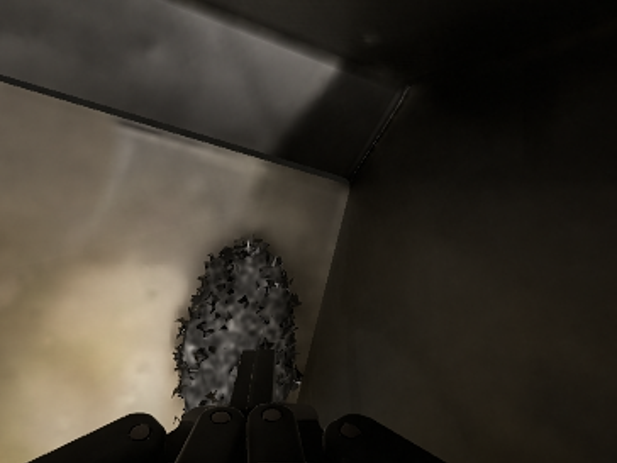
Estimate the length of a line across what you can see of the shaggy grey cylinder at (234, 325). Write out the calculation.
True span ≈ 5.3 cm
Endpoints: (178, 327), (294, 324)
Apparent span = √((294 - 178)² + (327 - 324)²) = 116 px
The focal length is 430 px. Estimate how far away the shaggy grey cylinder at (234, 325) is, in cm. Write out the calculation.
Distance = focal length × true span / apparent span = 430 × 5.3 / 116 = 19.6 cm
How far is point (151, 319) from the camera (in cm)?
19.6
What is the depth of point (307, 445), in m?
0.10
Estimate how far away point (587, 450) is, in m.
0.10
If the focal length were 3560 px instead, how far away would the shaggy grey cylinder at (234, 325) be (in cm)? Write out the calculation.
Distance = focal length × true span / apparent span = 3560 × 5.3 / 116 = 162.7 cm
